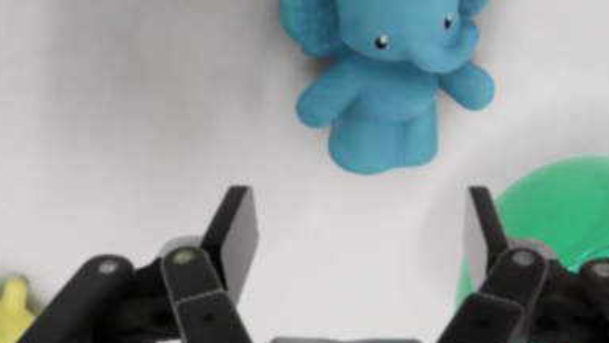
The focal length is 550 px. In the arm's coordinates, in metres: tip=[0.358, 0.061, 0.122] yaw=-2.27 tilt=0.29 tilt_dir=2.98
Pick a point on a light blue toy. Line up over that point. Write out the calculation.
Light blue toy: pixel (395, 68)
Spot straight below the gripper: (346, 129)
Gap right in the image: about 0.018 m
Gap up in the image: about 0.027 m
Image right, in the arm's axes = (cos(yaw), sin(yaw)) = (cos(-2.27), sin(-2.27)) = (-0.644, -0.765)
Image up, in the arm's axes = (-sin(yaw), cos(yaw)) = (0.765, -0.644)
Move = gap right * image right + gap up * image up = 0.018 * (-0.644, -0.765) + 0.027 * (0.765, -0.644) = (0.009, -0.031) m
Goal = tip + move = (0.358, 0.061) + (0.009, -0.031) = (0.367, 0.030) m
Length of the move = sqrt(0.009^2 + (-0.031)^2) = 0.032 m
Lined up to begin with (within 0.02 m)? 0.032 >= 0.02, so no
